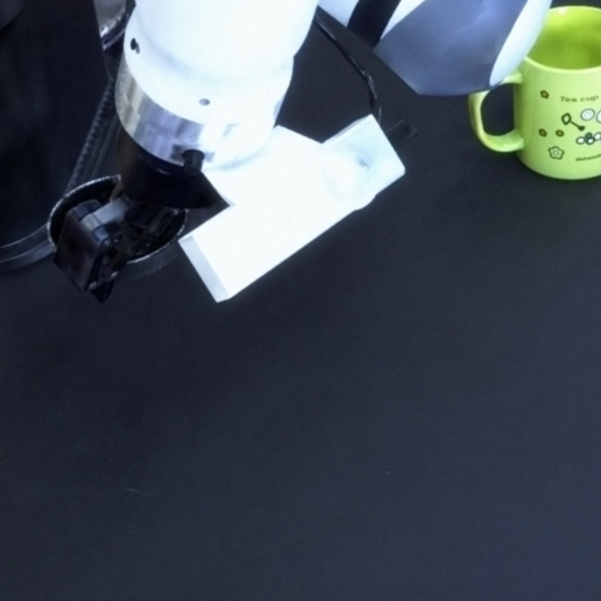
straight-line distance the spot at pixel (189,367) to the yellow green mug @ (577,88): 0.332 metres
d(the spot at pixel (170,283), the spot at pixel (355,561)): 0.285 metres
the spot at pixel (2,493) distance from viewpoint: 1.045 metres
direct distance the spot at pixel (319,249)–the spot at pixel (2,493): 0.291 metres
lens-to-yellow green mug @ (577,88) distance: 1.166 metres
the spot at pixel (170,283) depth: 1.177 metres
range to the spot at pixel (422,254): 1.176 metres
